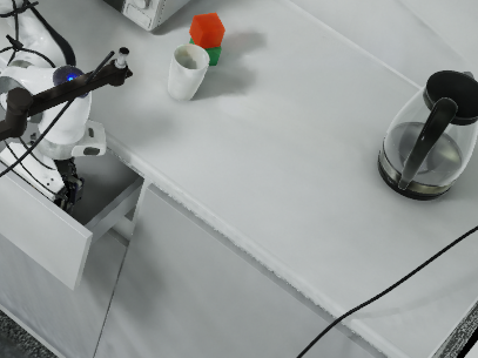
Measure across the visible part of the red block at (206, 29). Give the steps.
Actual size ~ 6.8 cm
Edge pixels: (204, 14), (209, 47)
Size in the image = sqrt((209 - 204)**2 + (47 - 14)**2) = 33 px
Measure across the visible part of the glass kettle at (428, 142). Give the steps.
Actual size ~ 24.4 cm
Edge pixels: (406, 187), (465, 71)
Size in the image = sqrt((465 - 406)**2 + (187 - 71)**2) = 130 px
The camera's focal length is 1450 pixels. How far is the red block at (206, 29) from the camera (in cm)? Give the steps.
Depth = focal length * actual size / size in the image = 1450 * 6.8 / 33 = 298.8 cm
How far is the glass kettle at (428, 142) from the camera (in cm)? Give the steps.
Depth = focal length * actual size / size in the image = 1450 * 24.4 / 130 = 272.2 cm
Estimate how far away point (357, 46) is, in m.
3.01
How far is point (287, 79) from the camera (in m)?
2.92
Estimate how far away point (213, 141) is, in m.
2.79
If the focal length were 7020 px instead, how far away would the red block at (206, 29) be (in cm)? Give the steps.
Depth = focal length * actual size / size in the image = 7020 * 6.8 / 33 = 1446.5 cm
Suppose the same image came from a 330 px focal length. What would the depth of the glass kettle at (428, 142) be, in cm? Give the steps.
Depth = focal length * actual size / size in the image = 330 * 24.4 / 130 = 61.9 cm
